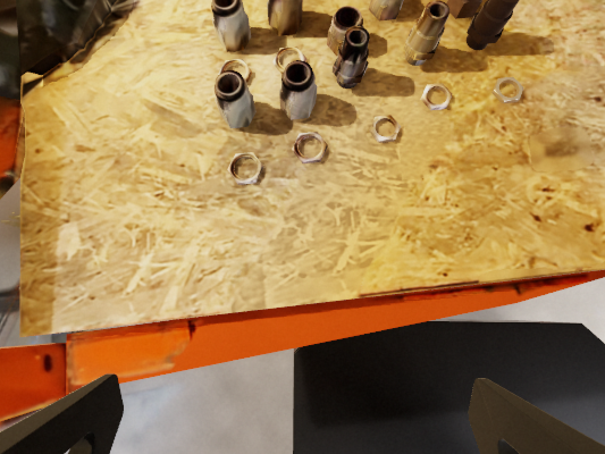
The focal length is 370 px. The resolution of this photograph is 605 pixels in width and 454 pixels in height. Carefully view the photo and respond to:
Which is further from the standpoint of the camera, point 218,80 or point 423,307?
point 423,307

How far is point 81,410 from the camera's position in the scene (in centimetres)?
8.4

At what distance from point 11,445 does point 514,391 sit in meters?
0.806

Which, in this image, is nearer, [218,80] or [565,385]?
[218,80]

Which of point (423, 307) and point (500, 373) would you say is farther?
point (500, 373)

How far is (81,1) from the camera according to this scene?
0.982 feet

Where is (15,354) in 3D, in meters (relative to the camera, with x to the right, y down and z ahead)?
(-0.195, 0.087, 0.242)

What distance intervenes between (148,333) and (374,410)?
530 millimetres

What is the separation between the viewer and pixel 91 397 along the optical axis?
89 mm

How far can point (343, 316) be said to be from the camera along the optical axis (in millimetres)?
288

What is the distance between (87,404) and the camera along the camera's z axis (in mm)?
87

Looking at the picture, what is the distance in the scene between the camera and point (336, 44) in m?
0.310

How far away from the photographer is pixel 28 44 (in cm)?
29.2

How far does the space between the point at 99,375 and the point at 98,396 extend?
22.1 cm

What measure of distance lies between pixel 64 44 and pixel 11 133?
8.5cm

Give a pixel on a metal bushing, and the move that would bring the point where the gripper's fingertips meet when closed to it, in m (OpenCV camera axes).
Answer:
[425, 26], offset (0.094, -0.198, 0.176)

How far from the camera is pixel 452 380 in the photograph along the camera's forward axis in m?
0.691

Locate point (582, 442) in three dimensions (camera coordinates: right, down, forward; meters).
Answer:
(0.052, 0.040, 0.071)

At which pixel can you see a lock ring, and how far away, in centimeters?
[397, 125], 30.4 centimeters
